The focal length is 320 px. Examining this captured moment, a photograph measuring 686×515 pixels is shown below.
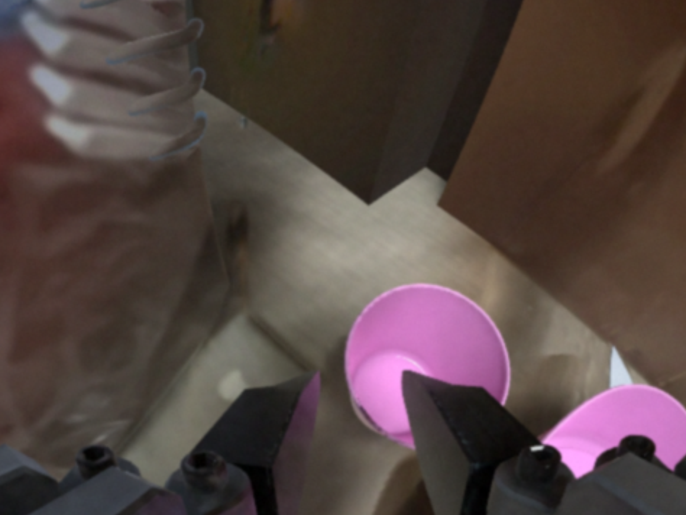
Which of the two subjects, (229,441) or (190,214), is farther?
(190,214)

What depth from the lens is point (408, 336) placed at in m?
0.19

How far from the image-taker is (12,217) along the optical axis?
5.5cm

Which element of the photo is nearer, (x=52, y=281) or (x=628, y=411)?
(x=52, y=281)

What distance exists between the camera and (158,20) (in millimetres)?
71

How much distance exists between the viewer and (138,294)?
12.0 cm

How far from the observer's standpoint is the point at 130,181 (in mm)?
93

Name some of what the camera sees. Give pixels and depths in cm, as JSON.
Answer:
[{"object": "white paper", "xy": [615, 369], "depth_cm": 20.6}]

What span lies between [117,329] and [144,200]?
0.06 metres

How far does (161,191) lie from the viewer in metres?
0.11

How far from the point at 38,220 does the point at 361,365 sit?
0.18 metres

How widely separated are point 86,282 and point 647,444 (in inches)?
5.80

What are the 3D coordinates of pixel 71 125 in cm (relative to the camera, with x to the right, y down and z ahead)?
(-7.8, -3.8, 6.3)

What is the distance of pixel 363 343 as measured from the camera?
6.76 inches

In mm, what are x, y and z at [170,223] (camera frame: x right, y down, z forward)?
(-74, -15, 123)

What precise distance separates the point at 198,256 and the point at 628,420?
11.83 inches

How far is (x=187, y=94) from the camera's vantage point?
0.09 metres

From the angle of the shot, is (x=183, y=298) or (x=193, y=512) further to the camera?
(x=183, y=298)
